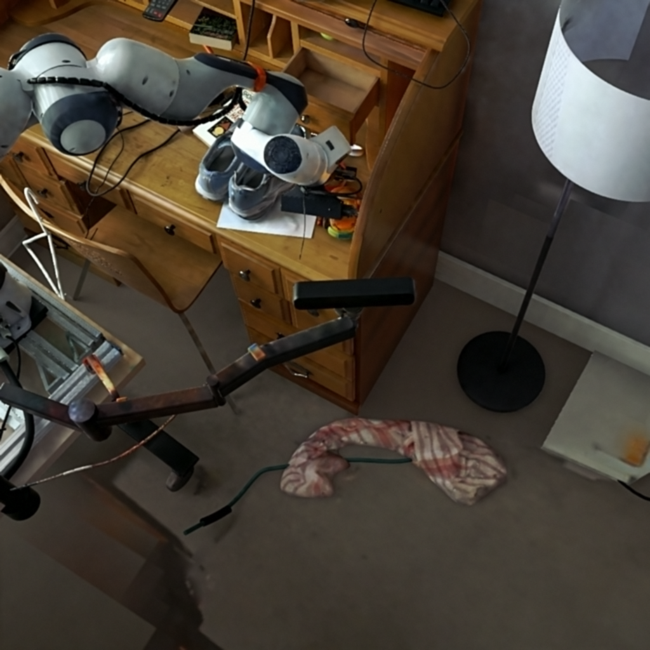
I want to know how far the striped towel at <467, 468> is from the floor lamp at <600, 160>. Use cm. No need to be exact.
111
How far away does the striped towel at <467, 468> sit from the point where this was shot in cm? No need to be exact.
217
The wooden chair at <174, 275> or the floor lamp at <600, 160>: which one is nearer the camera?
floor lamp
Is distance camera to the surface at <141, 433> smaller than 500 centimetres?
Yes
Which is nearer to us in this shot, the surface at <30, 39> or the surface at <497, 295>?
surface at <30, 39>
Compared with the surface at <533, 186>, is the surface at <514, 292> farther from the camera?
Yes
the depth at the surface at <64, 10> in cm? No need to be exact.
203
